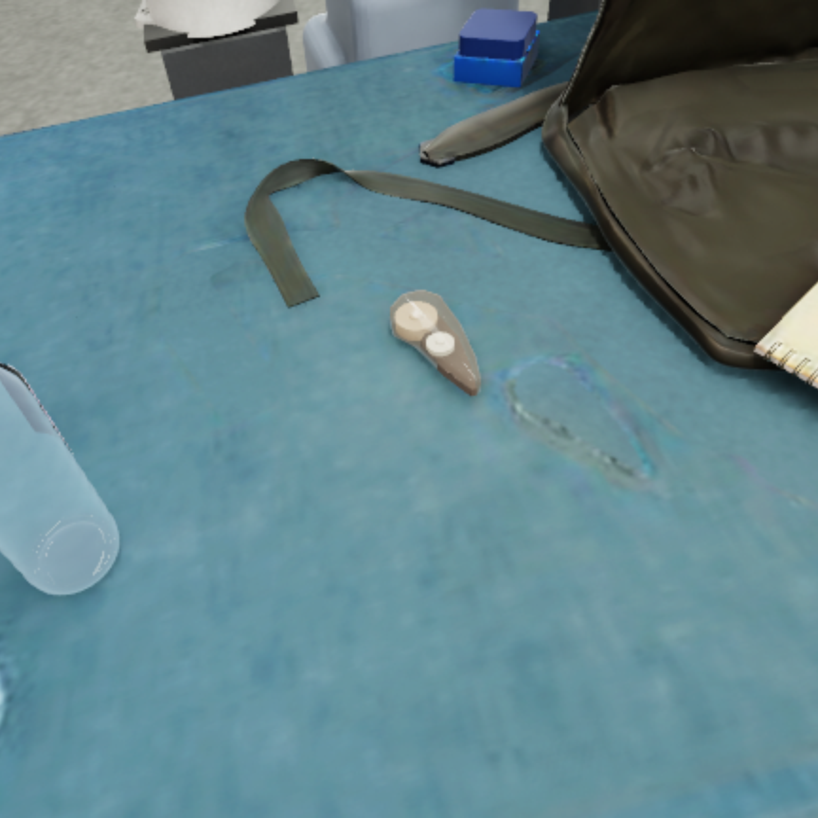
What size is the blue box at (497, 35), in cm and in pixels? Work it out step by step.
True size ~ 7.2 cm
Edges: (493, 84), (500, 9)
Apparent size = sqrt((500 - 493)**2 + (84 - 9)**2) = 75 px
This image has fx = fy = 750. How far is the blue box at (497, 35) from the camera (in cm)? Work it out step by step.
Depth = focal length * true size / apparent size = 750 * 7.2 / 75 = 72.0 cm
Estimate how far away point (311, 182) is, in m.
0.62
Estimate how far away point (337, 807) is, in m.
0.32
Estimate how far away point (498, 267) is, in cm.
52.7
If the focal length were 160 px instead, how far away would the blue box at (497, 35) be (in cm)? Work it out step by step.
Depth = focal length * true size / apparent size = 160 * 7.2 / 75 = 15.4 cm
